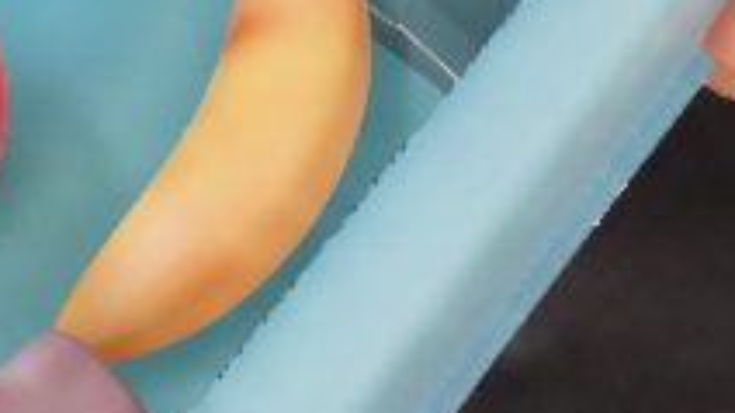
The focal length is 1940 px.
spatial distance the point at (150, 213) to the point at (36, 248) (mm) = 25
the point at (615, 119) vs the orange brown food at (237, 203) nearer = point at (615, 119)
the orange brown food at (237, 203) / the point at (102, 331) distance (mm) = 24
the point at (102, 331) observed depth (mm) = 243
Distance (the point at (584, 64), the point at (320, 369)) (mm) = 28
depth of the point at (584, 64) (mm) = 127
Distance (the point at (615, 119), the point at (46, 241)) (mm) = 144
